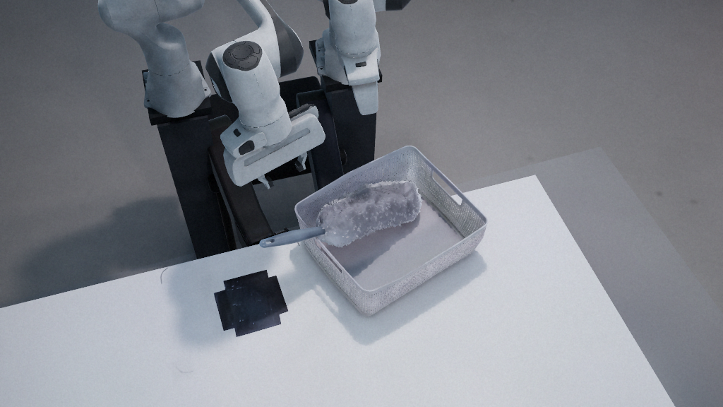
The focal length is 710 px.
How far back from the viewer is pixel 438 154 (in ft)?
9.305

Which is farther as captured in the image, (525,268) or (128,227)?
(128,227)

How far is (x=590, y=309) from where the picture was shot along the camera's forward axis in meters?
1.555

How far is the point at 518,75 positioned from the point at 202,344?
2121mm

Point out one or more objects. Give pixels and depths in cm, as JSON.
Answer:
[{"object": "grey duster", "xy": [344, 213], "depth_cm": 150.3}]

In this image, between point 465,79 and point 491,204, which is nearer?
point 491,204

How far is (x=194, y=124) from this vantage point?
6.514ft

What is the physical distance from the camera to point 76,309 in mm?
1531

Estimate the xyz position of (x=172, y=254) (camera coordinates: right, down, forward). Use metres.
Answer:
(-0.674, 0.180, 2.522)

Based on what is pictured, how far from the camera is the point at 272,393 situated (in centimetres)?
142.3

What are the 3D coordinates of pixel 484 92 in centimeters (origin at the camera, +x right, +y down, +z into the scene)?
(53.1, -48.2, 306.0)

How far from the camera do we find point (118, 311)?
1.529m

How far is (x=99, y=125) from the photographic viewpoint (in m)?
2.896

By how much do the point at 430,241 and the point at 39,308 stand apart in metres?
0.878

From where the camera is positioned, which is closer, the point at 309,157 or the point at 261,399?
the point at 261,399

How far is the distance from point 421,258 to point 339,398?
379 millimetres

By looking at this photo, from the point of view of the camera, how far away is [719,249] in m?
2.582

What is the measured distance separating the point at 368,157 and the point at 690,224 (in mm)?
1278
